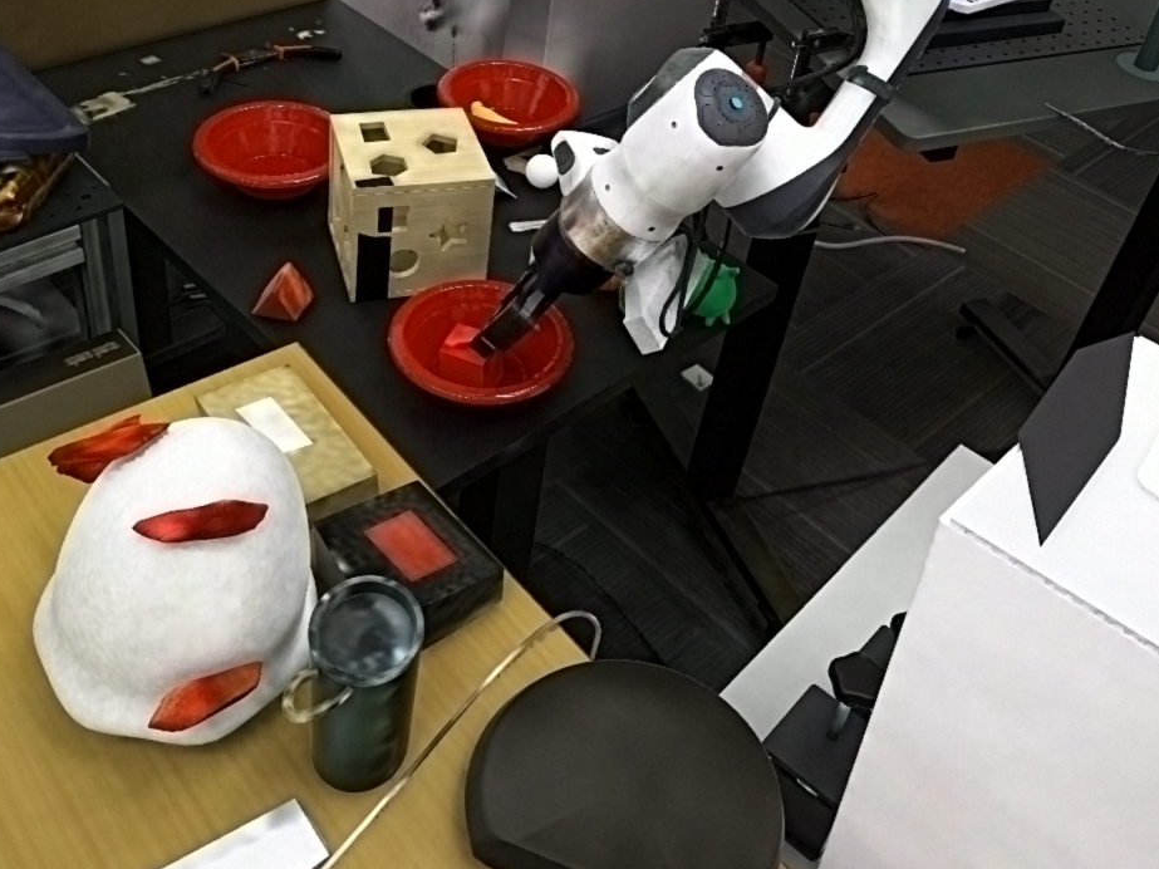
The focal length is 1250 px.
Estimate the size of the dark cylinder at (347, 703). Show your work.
Physical size: about 14.6 cm
Endpoints: (336, 788), (366, 575)
Size in the image = sqrt((366 - 336)^2 + (788 - 575)^2) = 215 px
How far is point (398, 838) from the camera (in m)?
0.816
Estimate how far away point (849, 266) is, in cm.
270.7
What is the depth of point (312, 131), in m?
1.467
